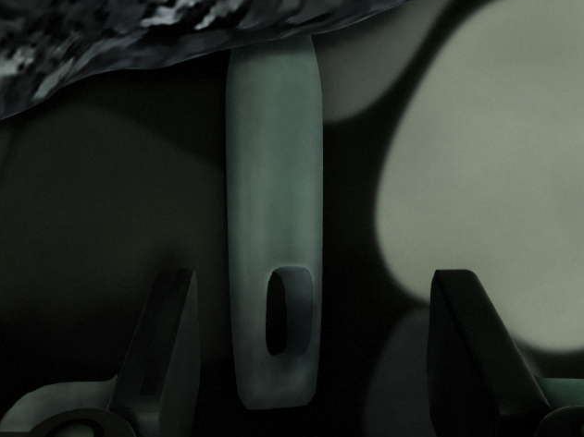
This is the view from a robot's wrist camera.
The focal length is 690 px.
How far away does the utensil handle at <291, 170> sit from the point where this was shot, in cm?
Somewhere near 16 centimetres.
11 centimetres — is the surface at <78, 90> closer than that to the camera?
No.
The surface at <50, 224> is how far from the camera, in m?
It's roughly 0.17 metres from the lens.
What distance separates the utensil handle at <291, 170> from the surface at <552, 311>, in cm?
Just about 7 centimetres.
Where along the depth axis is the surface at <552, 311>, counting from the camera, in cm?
It's roughly 15 centimetres from the lens.
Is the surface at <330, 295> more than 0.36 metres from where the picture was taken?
No.
